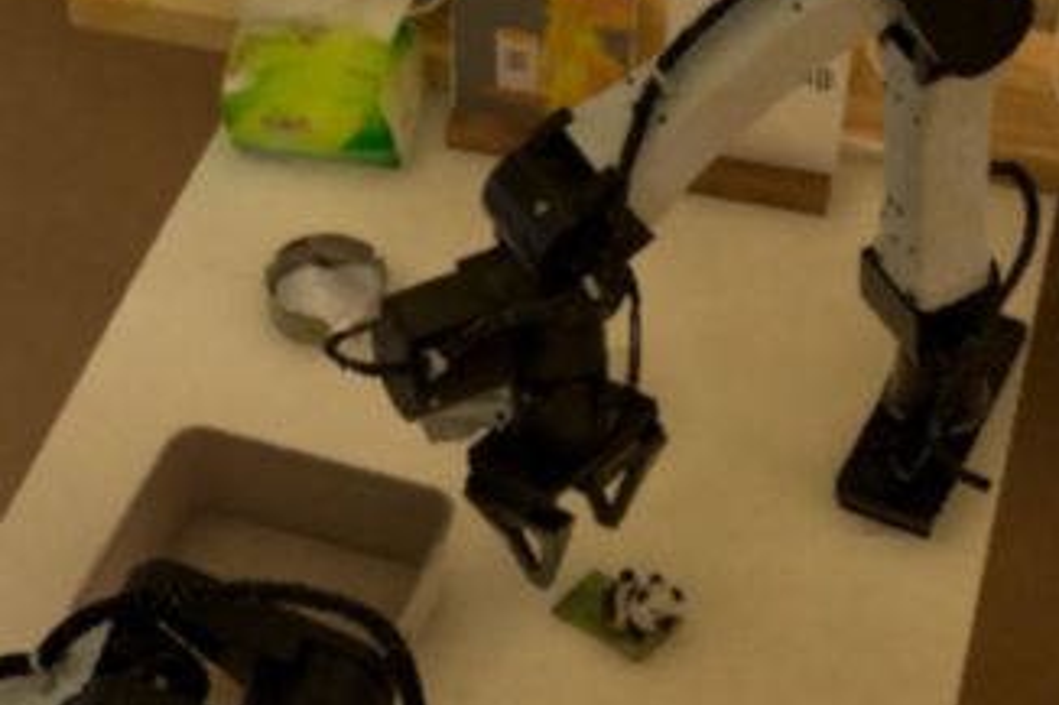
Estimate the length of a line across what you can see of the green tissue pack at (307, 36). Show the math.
Real size ≈ 13.0 cm
Edge pixels: (240, 25), (425, 56)
Size in pixels = sqrt((425 - 240)^2 + (56 - 25)^2) = 188 px
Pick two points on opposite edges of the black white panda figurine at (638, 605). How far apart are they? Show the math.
Real size ≈ 4.2 cm
Edge pixels: (620, 628), (662, 578)
Size in pixels = sqrt((662 - 620)^2 + (628 - 578)^2) = 65 px
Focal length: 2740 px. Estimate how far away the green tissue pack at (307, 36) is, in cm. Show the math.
Depth = focal length * real size / size in pixels = 2740 * 13.0 / 188 = 189.5 cm
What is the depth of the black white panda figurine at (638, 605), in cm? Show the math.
Depth = focal length * real size / size in pixels = 2740 * 4.2 / 65 = 177.0 cm
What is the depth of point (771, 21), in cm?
144.3
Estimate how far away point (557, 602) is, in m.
1.704
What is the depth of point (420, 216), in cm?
192.0
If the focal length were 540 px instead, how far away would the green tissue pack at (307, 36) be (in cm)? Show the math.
Depth = focal length * real size / size in pixels = 540 * 13.0 / 188 = 37.3 cm
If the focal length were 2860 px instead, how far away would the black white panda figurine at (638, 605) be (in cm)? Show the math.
Depth = focal length * real size / size in pixels = 2860 * 4.2 / 65 = 184.8 cm
